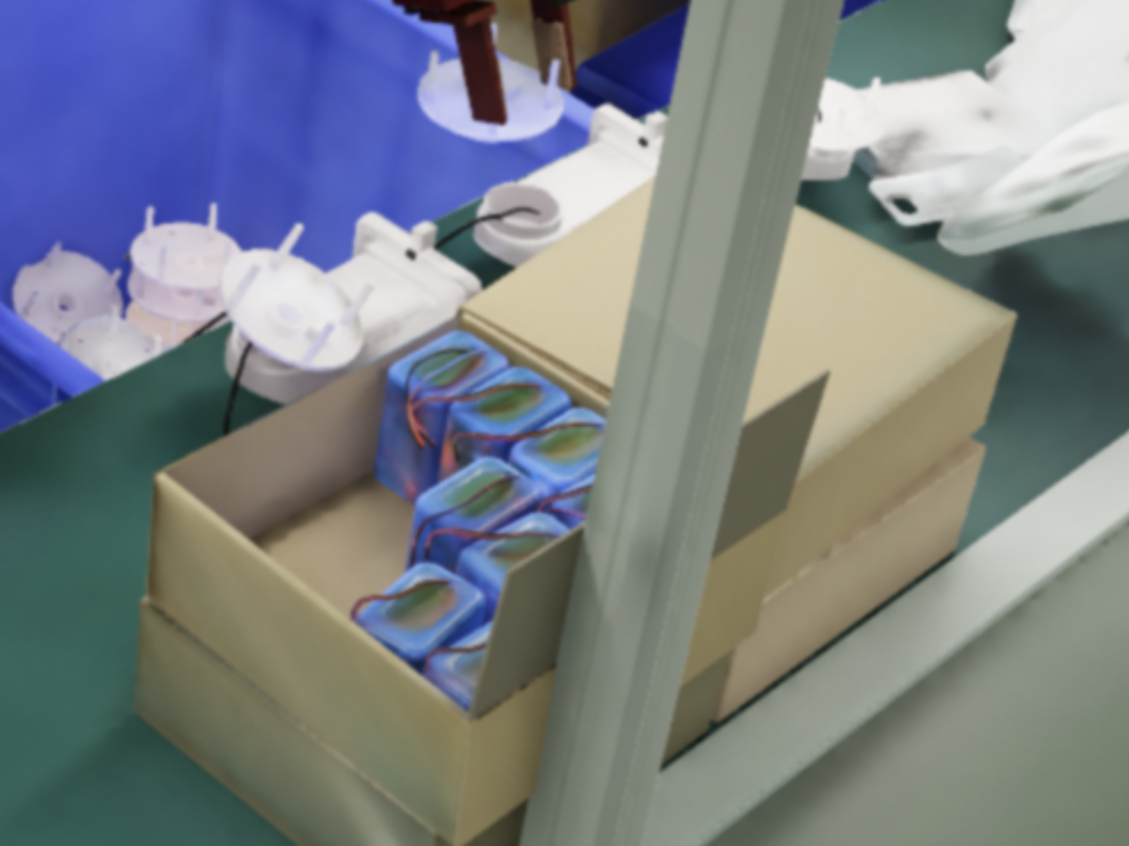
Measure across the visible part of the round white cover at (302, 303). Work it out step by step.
Physical size ≈ 8.4 cm
Edges: (237, 253), (360, 349)
Size in pixels = √((360 − 237)² + (349 − 253)²) = 156 px
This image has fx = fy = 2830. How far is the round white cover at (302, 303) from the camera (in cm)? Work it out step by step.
Depth = focal length × physical size / size in pixels = 2830 × 8.4 / 156 = 152.4 cm
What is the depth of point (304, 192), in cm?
218.3
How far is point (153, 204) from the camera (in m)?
2.23
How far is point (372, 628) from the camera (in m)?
1.22
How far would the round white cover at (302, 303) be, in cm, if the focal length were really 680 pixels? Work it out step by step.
Depth = focal length × physical size / size in pixels = 680 × 8.4 / 156 = 36.6 cm
